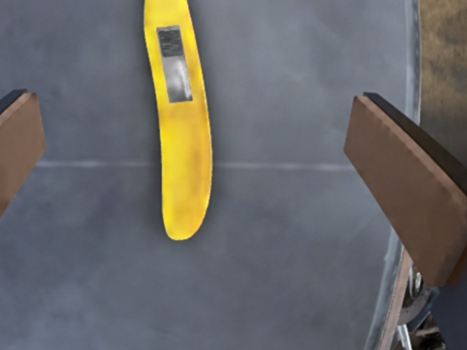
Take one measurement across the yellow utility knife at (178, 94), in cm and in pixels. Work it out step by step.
Real span ≈ 2.3 cm
Edges: (156, 97), (204, 92)
Span in pixels = √((204 - 156)² + (97 - 92)²) = 48 px
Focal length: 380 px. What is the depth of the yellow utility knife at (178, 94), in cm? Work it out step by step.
Depth = focal length × real span / span in pixels = 380 × 2.3 / 48 = 18.2 cm
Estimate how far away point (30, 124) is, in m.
0.08
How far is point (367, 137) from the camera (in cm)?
7.4
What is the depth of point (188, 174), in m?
0.18
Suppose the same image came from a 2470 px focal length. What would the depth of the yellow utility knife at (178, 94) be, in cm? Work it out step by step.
Depth = focal length × real span / span in pixels = 2470 × 2.3 / 48 = 118.4 cm
